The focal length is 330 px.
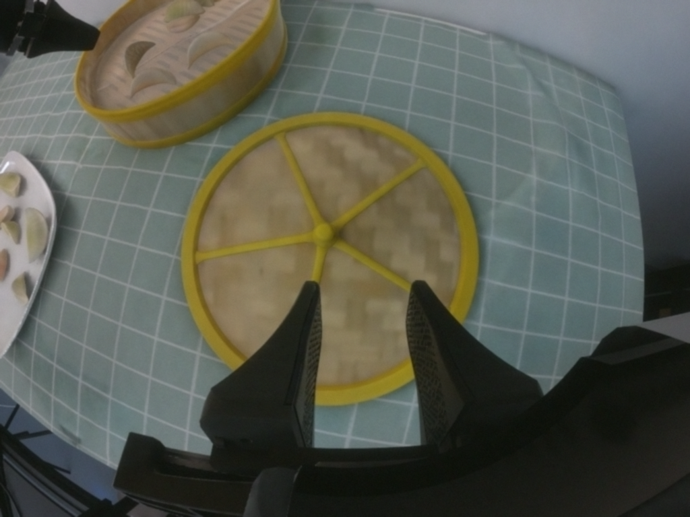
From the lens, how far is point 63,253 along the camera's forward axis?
0.275 metres

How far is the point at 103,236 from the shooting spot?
0.916 ft

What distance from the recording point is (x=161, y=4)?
0.306 metres

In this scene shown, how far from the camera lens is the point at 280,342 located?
0.094 m

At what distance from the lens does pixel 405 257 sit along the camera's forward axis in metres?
0.246

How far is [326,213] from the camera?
0.801 ft

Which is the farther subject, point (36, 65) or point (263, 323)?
point (36, 65)

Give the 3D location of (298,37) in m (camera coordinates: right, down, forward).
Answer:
(-0.055, -0.266, 0.326)

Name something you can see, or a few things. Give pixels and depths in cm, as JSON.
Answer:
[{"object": "bamboo steamer basket", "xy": [187, 112], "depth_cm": 26.0}, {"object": "green dumpling", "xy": [40, 228], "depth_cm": 26.0}, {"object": "beige dumpling", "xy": [146, 79], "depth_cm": 26.5}]

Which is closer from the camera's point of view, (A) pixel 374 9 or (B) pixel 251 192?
(B) pixel 251 192

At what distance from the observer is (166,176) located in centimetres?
29.0

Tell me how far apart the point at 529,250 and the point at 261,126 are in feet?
0.945

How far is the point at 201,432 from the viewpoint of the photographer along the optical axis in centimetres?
24.5

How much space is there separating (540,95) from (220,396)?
424 mm

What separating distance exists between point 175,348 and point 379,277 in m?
0.192

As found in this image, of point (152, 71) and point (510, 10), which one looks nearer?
point (152, 71)

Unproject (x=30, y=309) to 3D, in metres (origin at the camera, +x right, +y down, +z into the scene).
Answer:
(-0.384, 0.062, 0.262)

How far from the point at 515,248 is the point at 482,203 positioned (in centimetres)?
5.3
